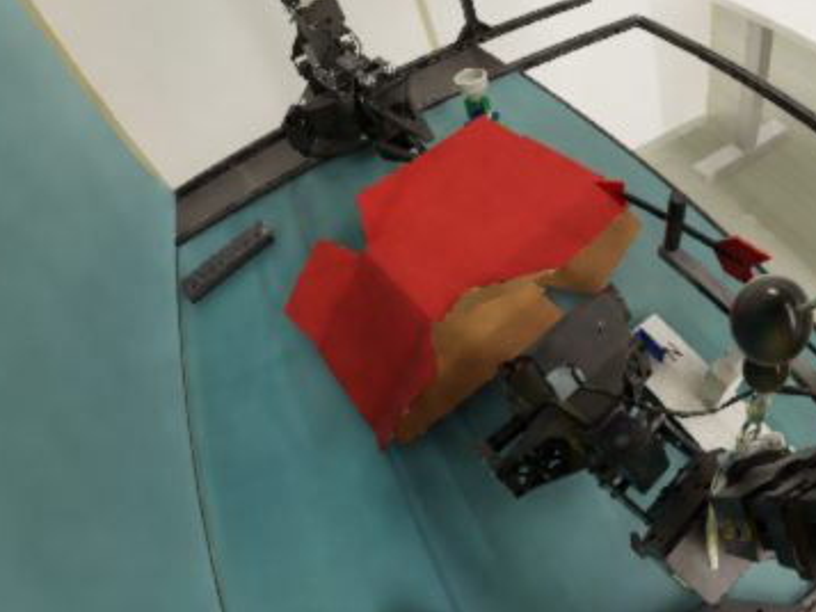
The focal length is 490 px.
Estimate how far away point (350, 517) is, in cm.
44.8
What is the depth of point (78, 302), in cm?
49.2
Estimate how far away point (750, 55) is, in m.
1.150
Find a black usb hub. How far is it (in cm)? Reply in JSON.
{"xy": [259, 243], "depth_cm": 71.4}
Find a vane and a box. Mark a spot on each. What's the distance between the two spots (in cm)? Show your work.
Vane: pixel (728, 252), depth ≈ 29.1 cm
Box: pixel (513, 234), depth ≈ 48.1 cm
Difference in the image plane ≈ 12.0 cm
Depth difference = 48.1 − 29.1 = 19.0 cm
Straight-line distance = √(difference in the image plane² + depth difference²) = √(12.0² + 19.0²) = 22.5 cm
